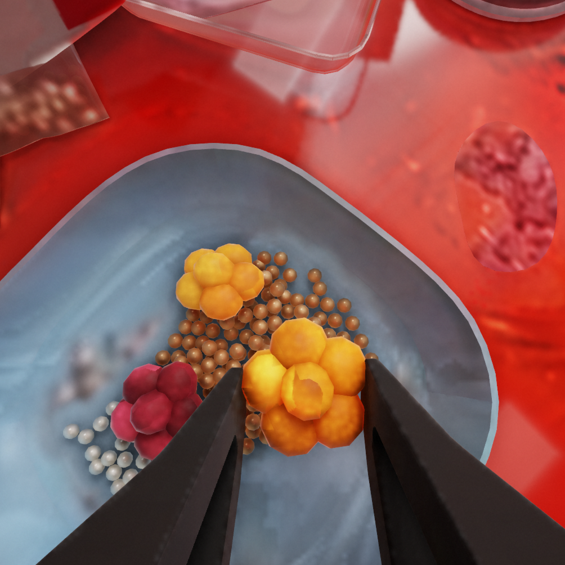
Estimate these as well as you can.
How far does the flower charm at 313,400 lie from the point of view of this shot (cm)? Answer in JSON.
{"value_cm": 8.0}
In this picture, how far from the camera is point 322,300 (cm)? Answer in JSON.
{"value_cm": 12.5}
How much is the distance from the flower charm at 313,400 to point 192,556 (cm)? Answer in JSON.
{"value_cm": 3.6}
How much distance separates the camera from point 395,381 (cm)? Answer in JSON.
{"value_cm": 7.7}
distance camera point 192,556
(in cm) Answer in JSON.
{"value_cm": 7.5}
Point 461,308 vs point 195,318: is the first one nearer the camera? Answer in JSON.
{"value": true}
